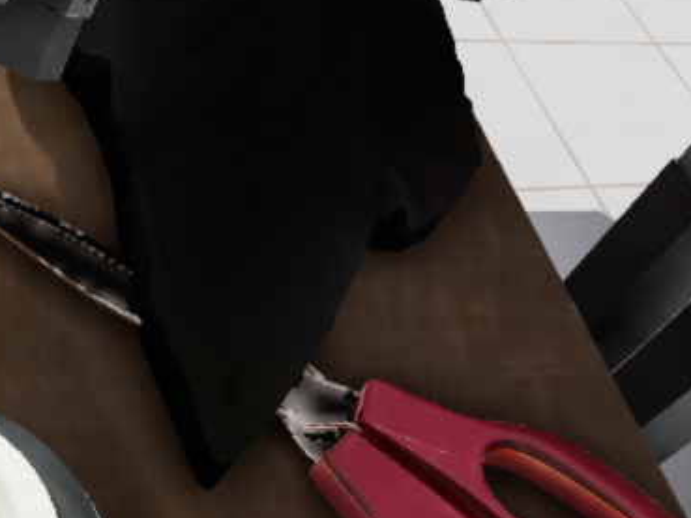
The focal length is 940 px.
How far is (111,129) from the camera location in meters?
0.252

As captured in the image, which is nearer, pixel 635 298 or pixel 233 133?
pixel 233 133

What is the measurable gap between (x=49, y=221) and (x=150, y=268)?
3.7 centimetres

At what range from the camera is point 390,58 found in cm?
29.4

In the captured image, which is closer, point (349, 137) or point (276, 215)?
point (276, 215)

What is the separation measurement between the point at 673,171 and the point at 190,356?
598mm

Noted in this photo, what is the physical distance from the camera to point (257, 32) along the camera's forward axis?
269 millimetres

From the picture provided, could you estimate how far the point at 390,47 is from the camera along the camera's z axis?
297 millimetres

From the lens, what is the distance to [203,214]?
0.236m

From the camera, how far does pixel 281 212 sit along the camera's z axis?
0.776ft

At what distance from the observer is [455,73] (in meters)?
0.312

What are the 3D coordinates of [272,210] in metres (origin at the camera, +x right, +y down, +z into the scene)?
(-0.019, -0.012, 0.237)

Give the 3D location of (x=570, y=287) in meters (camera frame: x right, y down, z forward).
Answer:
(0.191, 0.024, 0.845)

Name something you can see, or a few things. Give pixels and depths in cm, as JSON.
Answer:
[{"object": "red scissors", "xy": [427, 468], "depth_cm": 22.9}]

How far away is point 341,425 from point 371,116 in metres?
0.094

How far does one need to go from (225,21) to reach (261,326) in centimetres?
10.0

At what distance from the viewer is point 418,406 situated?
239 mm

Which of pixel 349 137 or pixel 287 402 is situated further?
pixel 349 137
